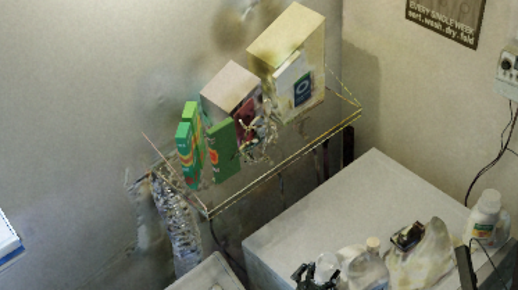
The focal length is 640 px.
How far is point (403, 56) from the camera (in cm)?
226.2
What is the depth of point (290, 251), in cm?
218.1
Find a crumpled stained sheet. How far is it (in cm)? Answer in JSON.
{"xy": [429, 251], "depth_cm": 210.3}
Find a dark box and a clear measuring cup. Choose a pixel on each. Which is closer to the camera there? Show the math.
Dark box: at (410, 237), depth ≈ 213.5 cm
Clear measuring cup: at (331, 264), depth ≈ 175.6 cm
Depths: 175.6 < 213.5
Closer: clear measuring cup
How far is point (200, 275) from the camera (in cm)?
204.9
